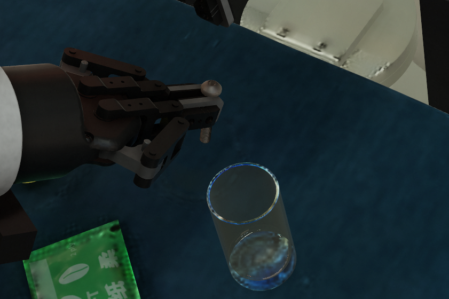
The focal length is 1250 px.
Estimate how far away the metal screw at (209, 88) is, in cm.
83.3
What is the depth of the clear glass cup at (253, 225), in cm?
95.1
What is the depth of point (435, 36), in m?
1.18
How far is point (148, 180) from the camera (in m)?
0.80
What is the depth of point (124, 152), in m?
0.80
